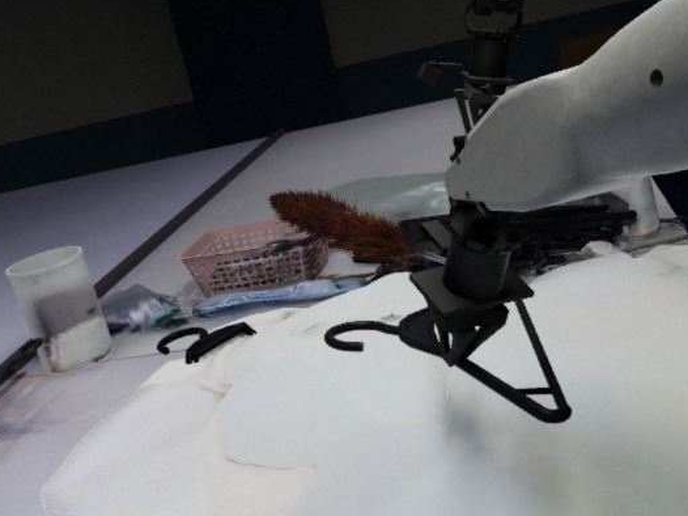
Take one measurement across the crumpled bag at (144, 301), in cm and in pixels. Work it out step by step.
True span ≈ 9.4 cm
Edge pixels: (142, 285), (148, 329)
Apparent span = √((148 - 142)² + (329 - 285)²) = 44 px
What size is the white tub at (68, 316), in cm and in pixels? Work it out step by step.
True span ≈ 25.5 cm
Edge pixels: (41, 252), (79, 369)
Apparent span = √((79 - 41)² + (369 - 252)²) = 123 px
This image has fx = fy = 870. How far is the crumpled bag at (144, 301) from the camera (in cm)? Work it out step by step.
Depth = focal length × true span / apparent span = 870 × 9.4 / 44 = 185.9 cm
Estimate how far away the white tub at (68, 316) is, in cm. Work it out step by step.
Depth = focal length × true span / apparent span = 870 × 25.5 / 123 = 180.4 cm
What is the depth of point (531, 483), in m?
0.84
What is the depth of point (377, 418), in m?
0.89
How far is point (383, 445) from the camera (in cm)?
86.4
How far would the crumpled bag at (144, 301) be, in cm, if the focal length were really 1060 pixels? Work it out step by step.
Depth = focal length × true span / apparent span = 1060 × 9.4 / 44 = 226.5 cm
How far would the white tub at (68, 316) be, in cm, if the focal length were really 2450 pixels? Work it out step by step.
Depth = focal length × true span / apparent span = 2450 × 25.5 / 123 = 507.9 cm
